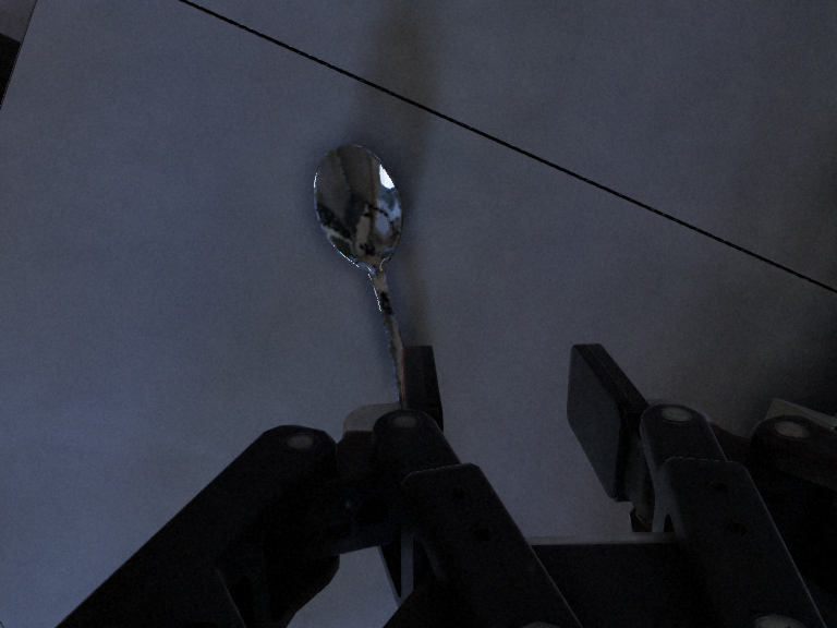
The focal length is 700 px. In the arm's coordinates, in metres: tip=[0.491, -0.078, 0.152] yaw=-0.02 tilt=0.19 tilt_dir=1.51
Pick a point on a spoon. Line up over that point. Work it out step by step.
Spoon: pixel (358, 224)
Where the gripper would land: (444, 301)
Error right in the picture ≈ -0.039 m
Error up in the picture ≈ 0.036 m
Picture right, in the arm's axes = (cos(yaw), sin(yaw)) = (cos(-0.02), sin(-0.02)) = (1.000, -0.020)
Picture up, in the arm's axes = (-sin(yaw), cos(yaw)) = (0.020, 1.000)
Move = error right × picture right + error up × picture up = -0.039 × (1.000, -0.020) + 0.036 × (0.020, 1.000) = (-0.038, 0.037) m
Goal = tip + move = (0.491, -0.078) + (-0.038, 0.037) = (0.453, -0.041) m
Distance to move = √((-0.038)² + 0.037²) = 0.053 m
Lined up before moving (within 0.02 m)? 0.053 ≥ 0.02, so no
